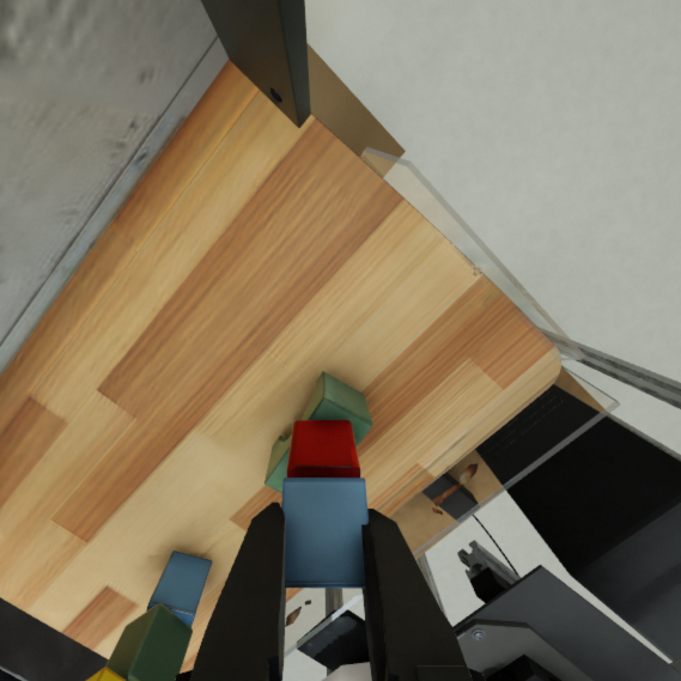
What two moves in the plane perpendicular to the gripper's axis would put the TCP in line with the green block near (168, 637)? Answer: Left: 9cm, down: 12cm.
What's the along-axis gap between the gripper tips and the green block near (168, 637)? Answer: 3cm.
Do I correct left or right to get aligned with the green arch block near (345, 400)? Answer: Right.
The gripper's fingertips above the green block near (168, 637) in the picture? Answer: Yes.
